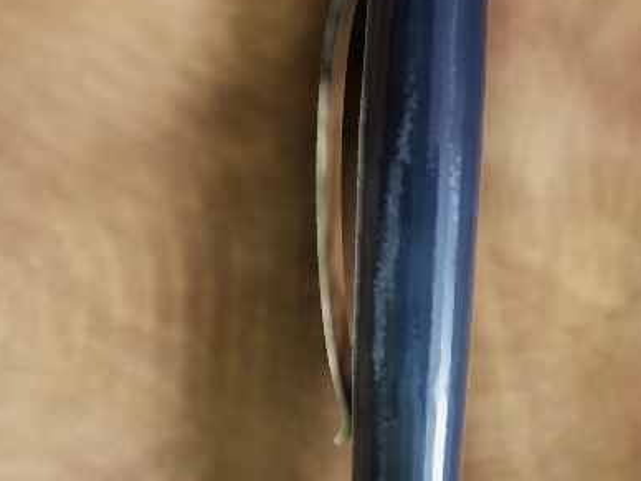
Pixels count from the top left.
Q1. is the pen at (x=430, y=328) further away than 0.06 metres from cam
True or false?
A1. true

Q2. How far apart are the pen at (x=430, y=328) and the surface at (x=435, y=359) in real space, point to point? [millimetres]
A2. 3 millimetres

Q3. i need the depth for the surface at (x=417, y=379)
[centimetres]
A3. 11.4 centimetres

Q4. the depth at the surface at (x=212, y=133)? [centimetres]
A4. 12.3 centimetres

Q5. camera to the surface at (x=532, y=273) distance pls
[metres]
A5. 0.128 metres

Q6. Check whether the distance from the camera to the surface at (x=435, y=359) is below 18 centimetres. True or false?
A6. true

